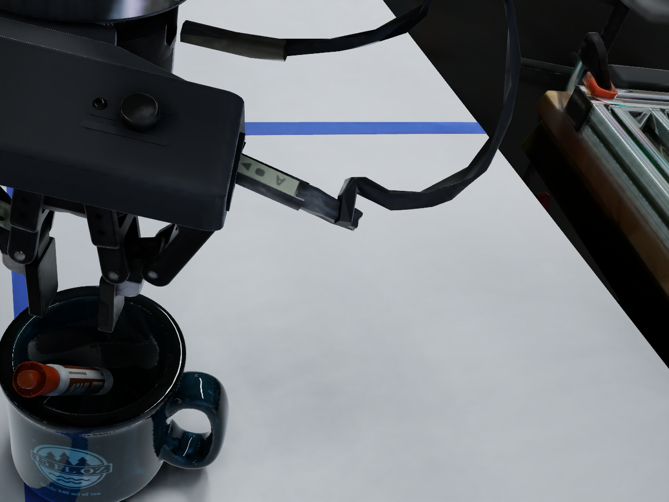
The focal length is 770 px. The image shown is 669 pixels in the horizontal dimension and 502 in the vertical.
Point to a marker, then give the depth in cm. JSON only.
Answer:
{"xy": [70, 386], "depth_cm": 43.3}

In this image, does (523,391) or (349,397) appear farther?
(523,391)

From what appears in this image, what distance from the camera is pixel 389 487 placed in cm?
52.1

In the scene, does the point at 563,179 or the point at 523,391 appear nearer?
the point at 523,391

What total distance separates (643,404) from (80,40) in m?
0.550

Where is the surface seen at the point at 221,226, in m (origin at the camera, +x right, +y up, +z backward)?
(-0.033, 0.007, -0.224)

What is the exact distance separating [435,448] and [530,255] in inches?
10.37

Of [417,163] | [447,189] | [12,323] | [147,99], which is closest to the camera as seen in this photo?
[147,99]

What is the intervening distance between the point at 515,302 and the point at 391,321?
0.416 ft

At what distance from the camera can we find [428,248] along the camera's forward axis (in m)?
0.719

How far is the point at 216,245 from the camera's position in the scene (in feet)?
2.162

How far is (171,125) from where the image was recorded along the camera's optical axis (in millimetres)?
215

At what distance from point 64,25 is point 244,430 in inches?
13.69

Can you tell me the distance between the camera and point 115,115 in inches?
8.37

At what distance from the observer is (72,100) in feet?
0.698

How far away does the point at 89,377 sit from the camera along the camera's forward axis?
46.4 cm

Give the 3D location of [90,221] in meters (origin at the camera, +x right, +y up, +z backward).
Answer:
(-0.105, 0.012, -0.329)

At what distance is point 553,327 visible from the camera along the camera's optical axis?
2.218ft
